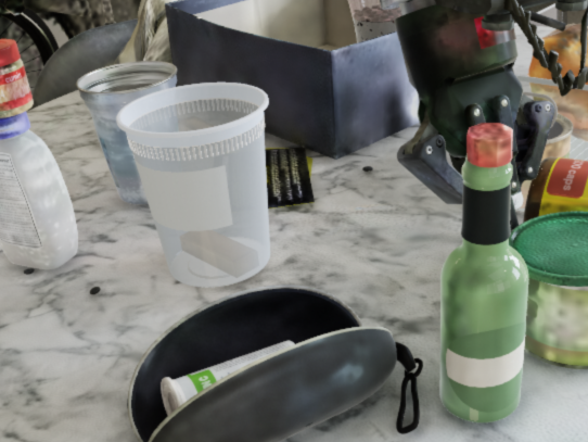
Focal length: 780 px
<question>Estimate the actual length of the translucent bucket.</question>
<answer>166 millimetres.</answer>
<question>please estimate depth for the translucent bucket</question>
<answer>569 millimetres.</answer>
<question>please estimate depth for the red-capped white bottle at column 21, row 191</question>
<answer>630 millimetres.</answer>
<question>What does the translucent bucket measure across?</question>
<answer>95 millimetres.</answer>
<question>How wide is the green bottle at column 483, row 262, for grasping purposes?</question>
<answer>48 millimetres.</answer>
